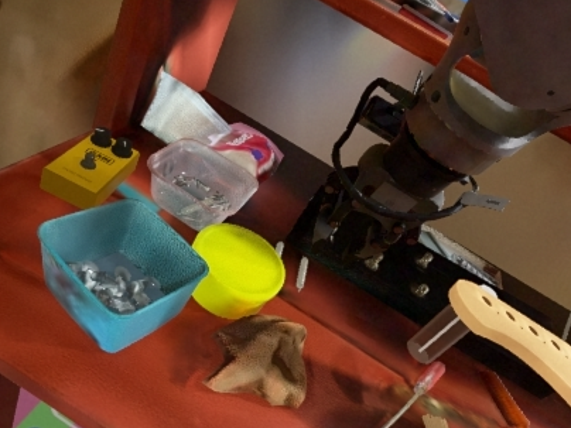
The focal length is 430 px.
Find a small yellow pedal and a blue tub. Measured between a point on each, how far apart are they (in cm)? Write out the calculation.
Small yellow pedal: at (75, 182), depth ≈ 42.7 cm
Blue tub: at (105, 232), depth ≈ 39.3 cm
Gap in the image plane ≈ 6.3 cm
Depth gap = 42.7 - 39.3 = 3.4 cm
Distance = √(gap in the image plane² + depth gap²) = √(6.3² + 3.4²) = 7.2 cm
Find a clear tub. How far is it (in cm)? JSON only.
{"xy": [191, 163], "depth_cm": 56.0}
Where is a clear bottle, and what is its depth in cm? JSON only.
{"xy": [450, 332], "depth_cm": 45.0}
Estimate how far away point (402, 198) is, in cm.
35.9
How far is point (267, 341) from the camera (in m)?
0.38
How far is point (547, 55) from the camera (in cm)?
22.6
